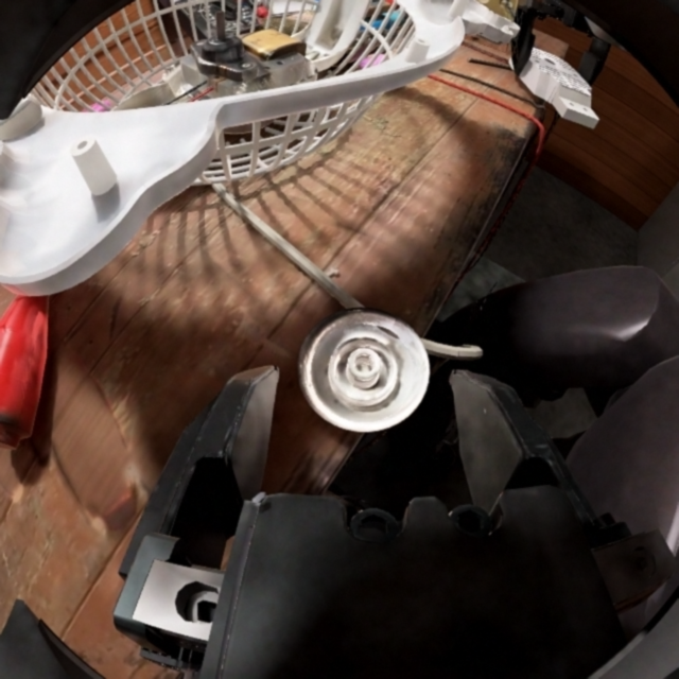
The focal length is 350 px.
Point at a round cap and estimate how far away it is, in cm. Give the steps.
Position in the image: (352, 377)
Edge pixels: (317, 323), (408, 414)
Span in the image = sqrt((408 - 317)^2 + (414 - 323)^2) = 129 px
True span: about 4.6 cm
Distance = focal length * true span / span in the image = 350 * 4.6 / 129 = 12.5 cm
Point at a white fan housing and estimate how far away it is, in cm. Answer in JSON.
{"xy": [88, 161], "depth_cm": 6.1}
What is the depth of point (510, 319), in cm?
23.7
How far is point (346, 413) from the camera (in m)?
0.118
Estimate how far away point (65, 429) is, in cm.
11.6
